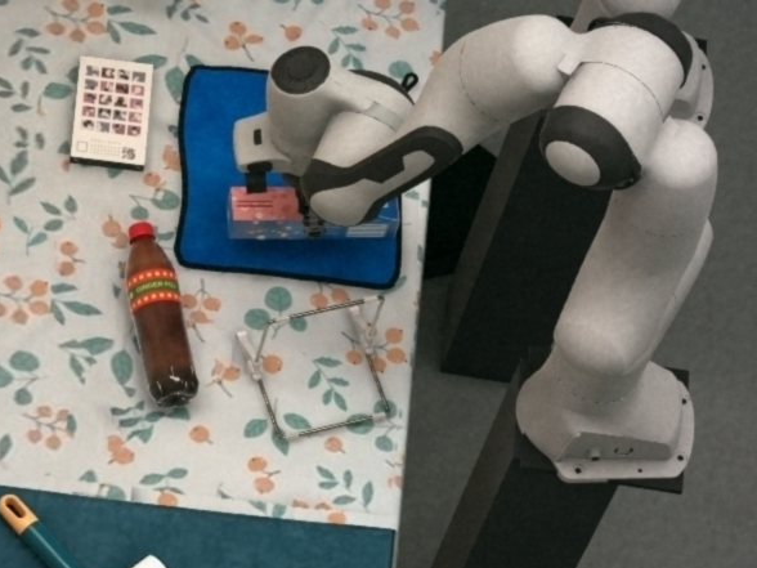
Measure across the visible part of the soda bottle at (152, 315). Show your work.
Actual size ≈ 6.4 cm
Edges: (132, 320), (183, 309)
Size in the image = √((183 - 132)² + (320 - 309)²) = 52 px
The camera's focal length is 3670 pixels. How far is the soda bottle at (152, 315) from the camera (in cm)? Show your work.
Depth = focal length × actual size / size in the image = 3670 × 6.4 / 52 = 451.7 cm
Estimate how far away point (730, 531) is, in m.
5.338
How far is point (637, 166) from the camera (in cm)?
397.9
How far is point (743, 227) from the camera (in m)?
5.585
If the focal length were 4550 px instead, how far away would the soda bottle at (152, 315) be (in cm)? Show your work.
Depth = focal length × actual size / size in the image = 4550 × 6.4 / 52 = 560.0 cm
